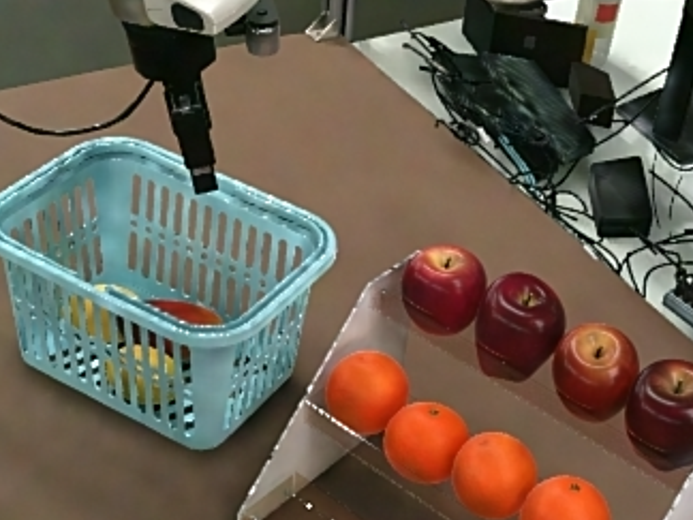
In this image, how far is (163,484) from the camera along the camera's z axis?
1.32 m

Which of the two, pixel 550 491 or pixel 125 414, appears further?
pixel 125 414

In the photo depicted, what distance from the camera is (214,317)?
56.67 inches

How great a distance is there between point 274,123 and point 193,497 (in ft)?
2.32

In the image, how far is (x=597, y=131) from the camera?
194.7cm

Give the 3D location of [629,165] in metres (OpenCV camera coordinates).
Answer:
(0.390, -0.130, 1.810)

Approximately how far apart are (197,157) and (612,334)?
0.39 m

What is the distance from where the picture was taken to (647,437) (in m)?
1.08

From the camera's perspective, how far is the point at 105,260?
59.92 inches

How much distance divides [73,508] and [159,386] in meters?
0.14

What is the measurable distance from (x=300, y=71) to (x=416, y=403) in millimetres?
895

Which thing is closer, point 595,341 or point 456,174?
point 595,341

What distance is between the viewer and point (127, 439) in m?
1.36

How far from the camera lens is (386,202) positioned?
1.74 metres

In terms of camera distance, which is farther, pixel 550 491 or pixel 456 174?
pixel 456 174

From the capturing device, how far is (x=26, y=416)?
1378 millimetres

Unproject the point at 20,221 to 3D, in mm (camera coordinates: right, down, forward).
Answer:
(-333, -40, 1378)
